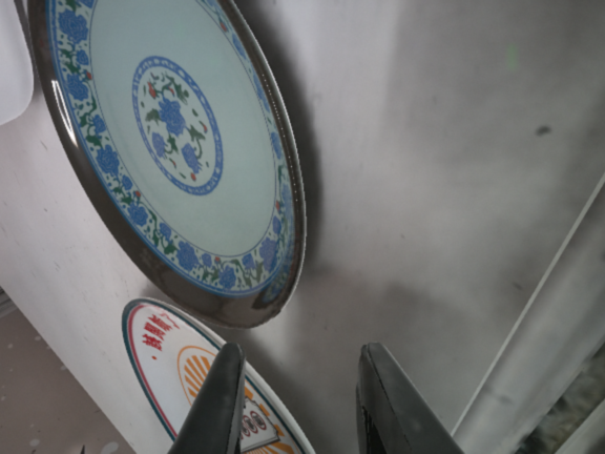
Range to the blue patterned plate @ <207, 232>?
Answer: The depth of the blue patterned plate @ <207, 232> is 20 centimeters.
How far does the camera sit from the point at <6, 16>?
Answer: From the lens, the point at <6, 16> is about 22 centimeters away.
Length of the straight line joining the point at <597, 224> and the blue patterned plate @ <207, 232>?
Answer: Going straight from the point at <597, 224> to the blue patterned plate @ <207, 232> covers 13 centimeters.
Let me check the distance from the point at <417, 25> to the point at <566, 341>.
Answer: The direct distance between the point at <417, 25> and the point at <566, 341> works out to 9 centimeters.
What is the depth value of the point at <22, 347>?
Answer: From the viewpoint of this photo, the point at <22, 347> is 75 centimeters away.
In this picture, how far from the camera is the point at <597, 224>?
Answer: The point at <597, 224> sits 12 centimeters from the camera.
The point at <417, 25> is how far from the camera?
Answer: Looking through the camera, the point at <417, 25> is about 10 centimeters away.
